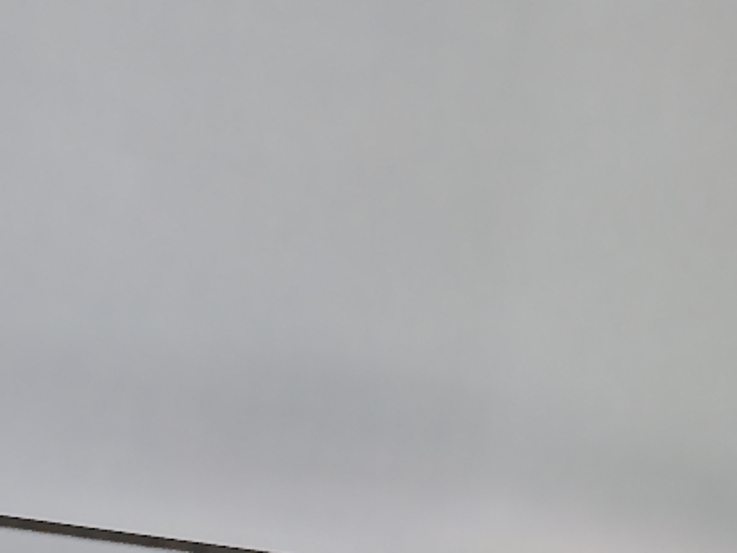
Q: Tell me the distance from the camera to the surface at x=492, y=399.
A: approx. 30.7 cm
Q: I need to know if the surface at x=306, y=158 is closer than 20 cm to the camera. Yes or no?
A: no
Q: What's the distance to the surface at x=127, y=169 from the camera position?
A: approx. 29.0 cm
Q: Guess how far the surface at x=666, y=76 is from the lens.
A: approx. 31.2 cm
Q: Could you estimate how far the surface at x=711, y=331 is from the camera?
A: approx. 31.6 cm
